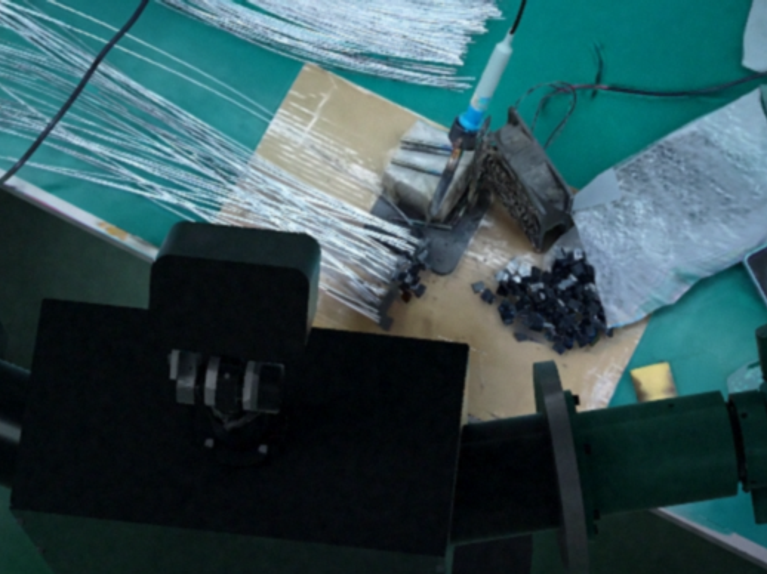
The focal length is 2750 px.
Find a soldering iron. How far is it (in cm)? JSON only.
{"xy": [468, 136], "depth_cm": 278.0}
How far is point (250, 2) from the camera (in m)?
3.030
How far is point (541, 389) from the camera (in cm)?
205.3
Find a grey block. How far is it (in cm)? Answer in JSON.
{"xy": [407, 187], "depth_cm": 291.4}
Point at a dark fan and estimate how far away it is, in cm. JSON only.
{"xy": [520, 184], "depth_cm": 292.6}
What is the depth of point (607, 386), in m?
2.904
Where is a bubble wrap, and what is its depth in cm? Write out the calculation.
Position in the image: (656, 200)
Endpoints: (635, 153), (710, 275)
Size in pixels = √((710 - 635)² + (275 - 153)²) = 143 px
Physical size ≈ 15.5 cm
Depth = focal length · physical size / size in pixels = 2750 · 15.5 / 143 = 298.1 cm
